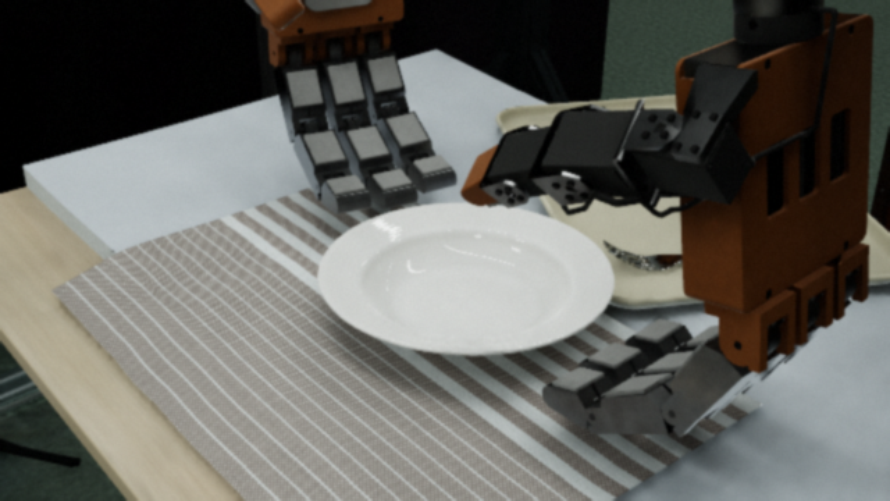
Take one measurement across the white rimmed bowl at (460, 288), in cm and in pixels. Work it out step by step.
True size ≈ 21.1 cm
Edges: (318, 271), (614, 287)
Size in pixels = √((614 − 318)² + (287 − 271)²) = 296 px
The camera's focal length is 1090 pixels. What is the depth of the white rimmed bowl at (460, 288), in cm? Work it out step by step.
Depth = focal length × true size ÷ size in pixels = 1090 × 21.1 ÷ 296 = 77.7 cm
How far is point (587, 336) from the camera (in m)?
0.781
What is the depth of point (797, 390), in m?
0.730
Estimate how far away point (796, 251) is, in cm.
54.9
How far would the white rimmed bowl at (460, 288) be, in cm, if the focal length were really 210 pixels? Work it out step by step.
Depth = focal length × true size ÷ size in pixels = 210 × 21.1 ÷ 296 = 15.0 cm
